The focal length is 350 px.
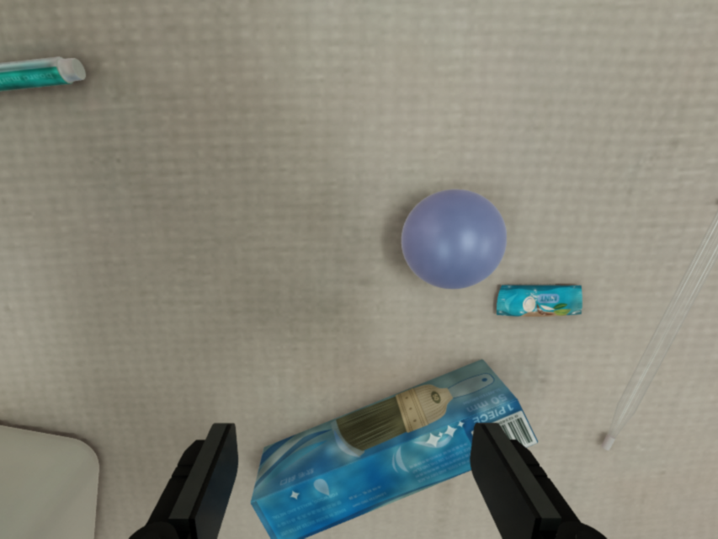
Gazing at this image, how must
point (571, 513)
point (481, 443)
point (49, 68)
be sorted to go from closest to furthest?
point (571, 513)
point (481, 443)
point (49, 68)

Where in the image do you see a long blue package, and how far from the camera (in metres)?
[300,482], 0.243 metres

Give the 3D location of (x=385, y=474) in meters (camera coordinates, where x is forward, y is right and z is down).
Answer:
(0.246, 0.018, 0.143)

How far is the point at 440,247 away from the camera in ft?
0.665

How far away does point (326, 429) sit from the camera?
11.21 inches

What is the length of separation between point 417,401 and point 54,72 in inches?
13.00

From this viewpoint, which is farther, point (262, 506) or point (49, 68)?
point (262, 506)

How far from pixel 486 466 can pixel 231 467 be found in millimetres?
85

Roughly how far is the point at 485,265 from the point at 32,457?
35.3 centimetres

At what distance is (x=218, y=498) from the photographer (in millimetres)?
102

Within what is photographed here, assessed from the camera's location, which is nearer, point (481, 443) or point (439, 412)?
point (481, 443)

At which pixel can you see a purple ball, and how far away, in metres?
(450, 229), 0.200 metres

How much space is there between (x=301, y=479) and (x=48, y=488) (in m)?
0.182

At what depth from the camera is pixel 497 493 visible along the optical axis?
0.362 feet

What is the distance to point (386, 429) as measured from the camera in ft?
0.846

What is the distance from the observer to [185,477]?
100mm

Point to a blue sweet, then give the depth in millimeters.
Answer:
(518,296), 270 millimeters

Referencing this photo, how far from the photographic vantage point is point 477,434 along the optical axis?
125mm

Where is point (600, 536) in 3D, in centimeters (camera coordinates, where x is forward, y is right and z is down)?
(8.7, 5.6, 6.3)

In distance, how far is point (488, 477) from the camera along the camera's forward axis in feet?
0.383
